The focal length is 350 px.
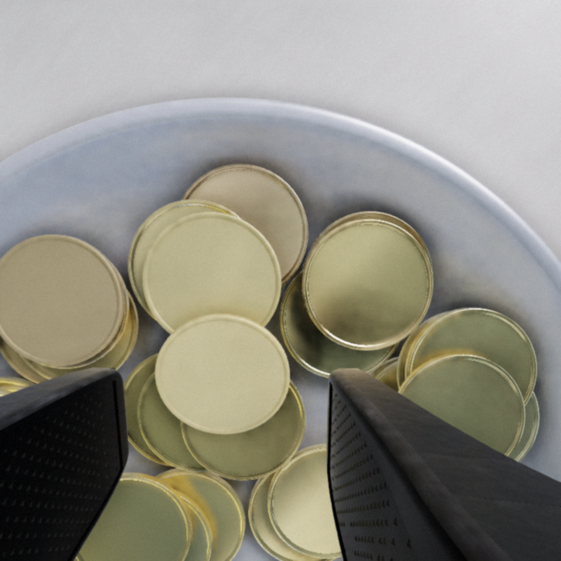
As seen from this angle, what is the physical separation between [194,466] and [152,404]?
0.070 feet

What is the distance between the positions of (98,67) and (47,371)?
8.3 centimetres

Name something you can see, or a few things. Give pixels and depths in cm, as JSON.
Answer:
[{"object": "dull brownish-gold coin", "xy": [73, 298], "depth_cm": 9.0}, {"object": "gold coin", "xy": [218, 374], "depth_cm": 8.8}]

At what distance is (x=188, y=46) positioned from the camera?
0.095 m

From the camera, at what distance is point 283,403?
0.311ft

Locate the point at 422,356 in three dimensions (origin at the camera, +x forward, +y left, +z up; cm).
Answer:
(9.0, -3.6, -1.9)

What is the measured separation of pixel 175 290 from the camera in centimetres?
8.6

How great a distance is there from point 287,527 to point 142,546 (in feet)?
0.134

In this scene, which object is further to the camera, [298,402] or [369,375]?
[298,402]

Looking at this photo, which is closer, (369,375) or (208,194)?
(369,375)

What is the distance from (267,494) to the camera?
0.332 ft

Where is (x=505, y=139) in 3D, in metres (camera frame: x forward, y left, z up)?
(0.098, -0.063, 0.039)

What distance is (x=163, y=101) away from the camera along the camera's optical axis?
0.314 feet

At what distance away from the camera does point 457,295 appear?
99 millimetres

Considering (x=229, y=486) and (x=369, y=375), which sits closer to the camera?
(x=369, y=375)

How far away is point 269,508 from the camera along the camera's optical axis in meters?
0.099

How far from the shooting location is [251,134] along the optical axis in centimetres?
8.3

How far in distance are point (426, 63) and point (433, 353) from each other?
7.8 centimetres
